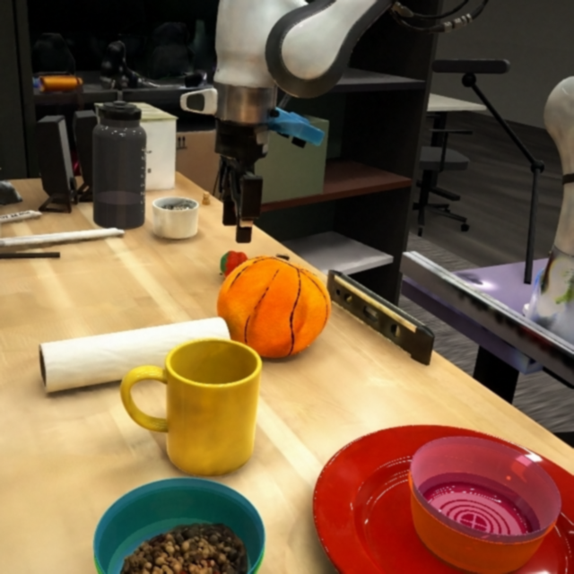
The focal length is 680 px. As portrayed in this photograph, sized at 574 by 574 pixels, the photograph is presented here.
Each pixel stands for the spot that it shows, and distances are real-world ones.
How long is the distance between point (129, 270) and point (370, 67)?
6.634 ft

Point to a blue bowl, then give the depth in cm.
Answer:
(113,541), 49.8 cm

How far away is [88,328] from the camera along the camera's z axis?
0.858 metres

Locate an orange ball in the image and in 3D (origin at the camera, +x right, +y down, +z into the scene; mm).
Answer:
(282,297), at (-5, 12, 782)

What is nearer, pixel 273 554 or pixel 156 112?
pixel 273 554

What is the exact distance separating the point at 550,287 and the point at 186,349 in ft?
2.080

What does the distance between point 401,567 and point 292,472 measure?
14.0 centimetres

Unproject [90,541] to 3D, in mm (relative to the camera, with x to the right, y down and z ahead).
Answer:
(-156, 202, 537)

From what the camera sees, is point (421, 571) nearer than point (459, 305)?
Yes

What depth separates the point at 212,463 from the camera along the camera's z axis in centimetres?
60.8

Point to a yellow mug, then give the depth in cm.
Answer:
[212,377], 66.3 cm

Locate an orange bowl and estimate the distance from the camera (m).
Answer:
[428,531], 0.531 m

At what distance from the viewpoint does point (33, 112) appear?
1671mm

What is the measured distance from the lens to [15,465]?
612 mm

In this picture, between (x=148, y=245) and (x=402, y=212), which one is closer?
(x=148, y=245)

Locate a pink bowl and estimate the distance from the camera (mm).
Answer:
[454,485], 605 mm

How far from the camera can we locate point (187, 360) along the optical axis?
644 millimetres

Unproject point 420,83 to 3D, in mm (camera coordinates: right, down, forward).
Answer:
(501, -765, 2552)

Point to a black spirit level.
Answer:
[356, 303]

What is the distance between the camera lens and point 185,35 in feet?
6.660

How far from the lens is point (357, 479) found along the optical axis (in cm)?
60.5

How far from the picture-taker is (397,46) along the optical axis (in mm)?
2642

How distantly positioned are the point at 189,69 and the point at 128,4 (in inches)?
12.58
